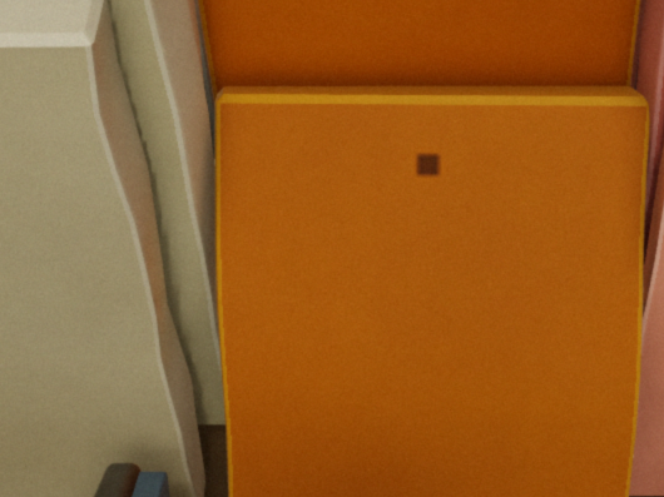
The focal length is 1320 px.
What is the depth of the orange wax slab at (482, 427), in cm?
15.7
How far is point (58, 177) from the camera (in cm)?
12.9
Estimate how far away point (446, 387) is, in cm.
15.7
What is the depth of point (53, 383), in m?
0.155
